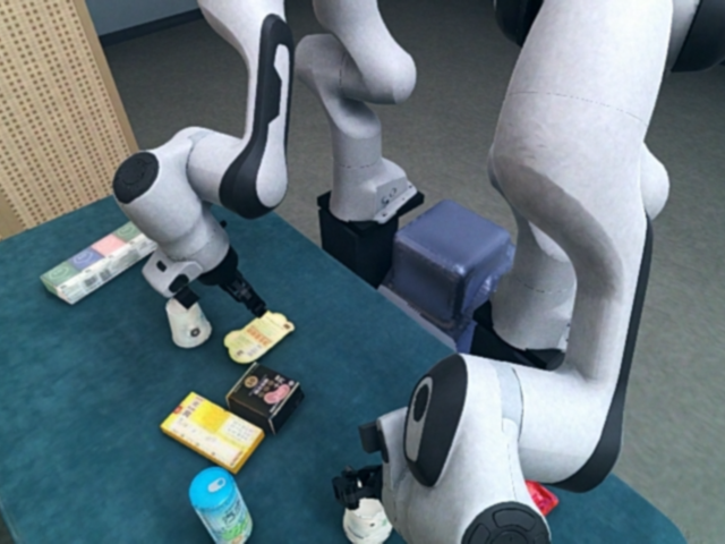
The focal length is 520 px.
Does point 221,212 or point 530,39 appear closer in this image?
point 530,39

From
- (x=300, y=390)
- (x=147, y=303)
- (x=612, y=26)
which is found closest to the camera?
(x=612, y=26)

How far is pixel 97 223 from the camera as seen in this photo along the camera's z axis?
1266 mm

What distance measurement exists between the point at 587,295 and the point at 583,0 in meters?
0.23

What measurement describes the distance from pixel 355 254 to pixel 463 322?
0.30 metres

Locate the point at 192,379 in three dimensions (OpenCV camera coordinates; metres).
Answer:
(-0.304, 0.191, 0.944)

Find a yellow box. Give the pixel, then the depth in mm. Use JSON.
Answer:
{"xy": [188, 425], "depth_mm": 857}

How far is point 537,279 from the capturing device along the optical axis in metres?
0.85

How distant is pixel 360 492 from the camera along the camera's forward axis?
22.51 inches

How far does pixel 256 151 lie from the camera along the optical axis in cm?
66.9

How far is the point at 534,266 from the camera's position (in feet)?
2.75

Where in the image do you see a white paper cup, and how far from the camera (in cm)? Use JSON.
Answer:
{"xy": [194, 329], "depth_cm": 97.5}

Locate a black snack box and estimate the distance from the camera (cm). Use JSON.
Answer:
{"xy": [276, 397], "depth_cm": 85.9}

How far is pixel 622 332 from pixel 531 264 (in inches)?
16.82

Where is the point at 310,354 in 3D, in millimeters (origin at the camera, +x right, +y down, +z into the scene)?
(-95, 153, 976)

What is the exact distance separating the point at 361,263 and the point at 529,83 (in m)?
0.93

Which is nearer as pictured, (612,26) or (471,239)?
(612,26)

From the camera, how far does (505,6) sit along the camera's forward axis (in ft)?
1.52

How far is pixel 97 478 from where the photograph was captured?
0.82 meters

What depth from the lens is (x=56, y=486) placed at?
811mm

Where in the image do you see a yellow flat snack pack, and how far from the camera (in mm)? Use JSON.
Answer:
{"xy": [241, 350], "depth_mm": 967}
